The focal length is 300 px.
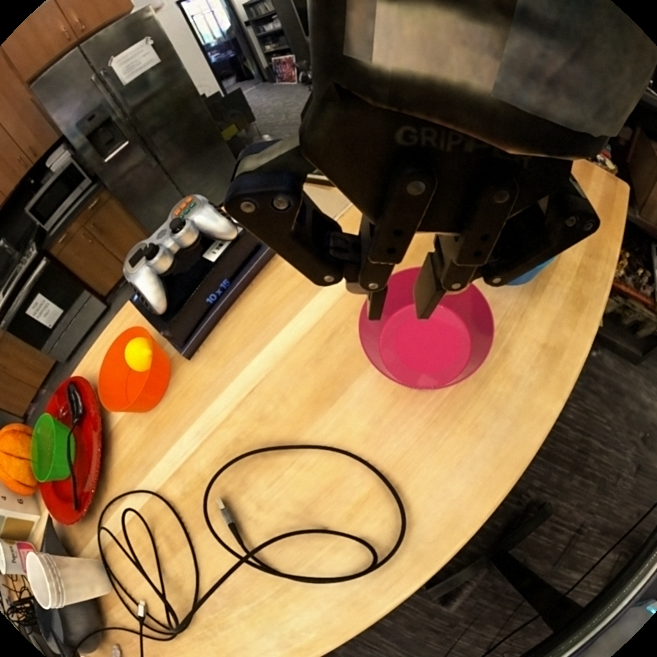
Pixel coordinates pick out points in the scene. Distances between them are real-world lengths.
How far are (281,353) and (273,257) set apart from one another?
146 millimetres

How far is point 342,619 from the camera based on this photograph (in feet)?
0.589

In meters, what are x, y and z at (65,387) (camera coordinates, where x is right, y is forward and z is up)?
(-0.476, 0.386, -0.106)

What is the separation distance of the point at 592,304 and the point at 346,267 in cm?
31.9

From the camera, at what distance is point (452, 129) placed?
56 mm

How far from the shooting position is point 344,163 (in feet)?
0.227

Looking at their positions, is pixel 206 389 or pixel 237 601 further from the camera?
pixel 206 389

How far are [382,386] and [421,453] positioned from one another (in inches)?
2.93

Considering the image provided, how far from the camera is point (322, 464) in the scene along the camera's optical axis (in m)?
0.258

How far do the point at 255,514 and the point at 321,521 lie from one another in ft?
0.221

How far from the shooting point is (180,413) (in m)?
0.324

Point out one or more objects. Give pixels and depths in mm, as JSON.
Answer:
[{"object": "green bowl", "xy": [46, 452], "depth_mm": 336}, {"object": "orange bowl", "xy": [119, 378], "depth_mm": 358}, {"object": "book", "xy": [213, 314], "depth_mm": 355}, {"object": "silver game controller", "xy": [144, 265], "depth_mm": 299}, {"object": "black cable", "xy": [238, 539], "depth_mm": 230}]

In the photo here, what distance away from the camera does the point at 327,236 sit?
119 mm

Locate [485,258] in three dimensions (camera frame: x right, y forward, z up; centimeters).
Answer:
(5.5, 9.4, 2.5)

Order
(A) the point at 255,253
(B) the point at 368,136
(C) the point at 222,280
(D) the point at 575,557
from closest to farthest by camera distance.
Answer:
(B) the point at 368,136
(C) the point at 222,280
(A) the point at 255,253
(D) the point at 575,557

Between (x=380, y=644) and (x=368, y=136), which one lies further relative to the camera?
(x=380, y=644)

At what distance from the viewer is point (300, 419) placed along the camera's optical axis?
0.931 ft

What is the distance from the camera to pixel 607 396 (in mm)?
921
